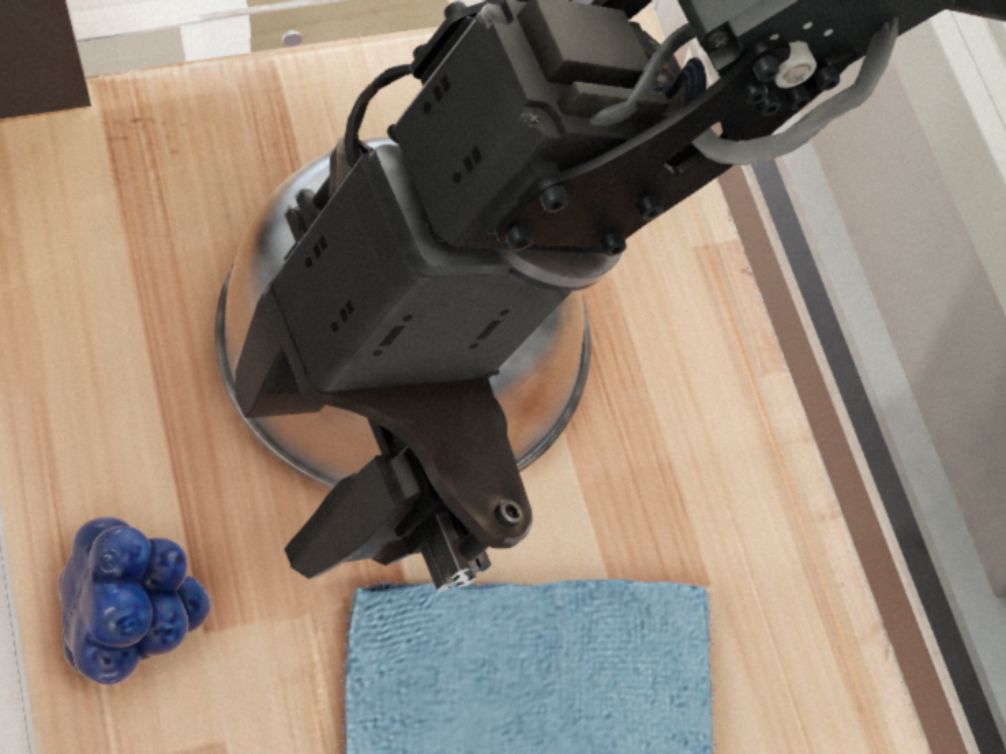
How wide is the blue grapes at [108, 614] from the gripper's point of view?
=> 40 mm.
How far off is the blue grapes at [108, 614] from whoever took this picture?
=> 430 mm.
